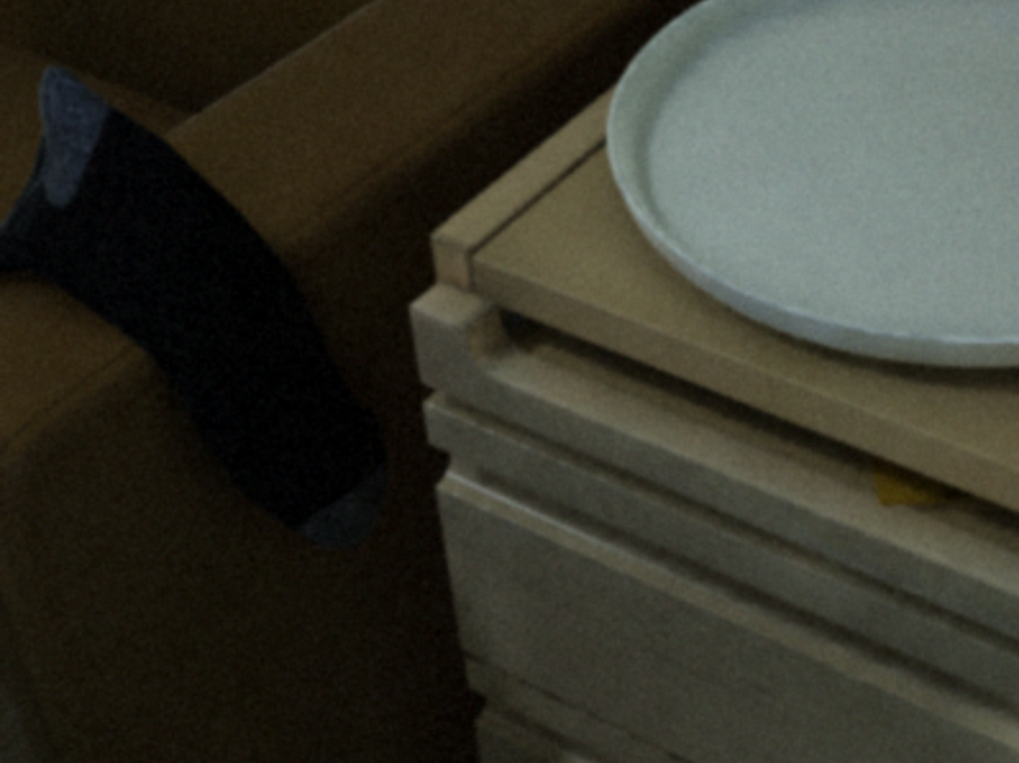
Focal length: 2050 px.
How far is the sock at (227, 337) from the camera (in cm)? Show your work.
True span ~ 18.3 cm
Edge pixels: (35, 163), (386, 482)
Apparent span = sqrt((386 - 35)**2 + (482 - 163)**2) = 474 px
Depth = focal length * true span / apparent span = 2050 * 18.3 / 474 = 79.1 cm
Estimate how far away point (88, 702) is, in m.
0.806
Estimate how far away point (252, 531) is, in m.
0.852
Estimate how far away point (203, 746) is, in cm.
88.0
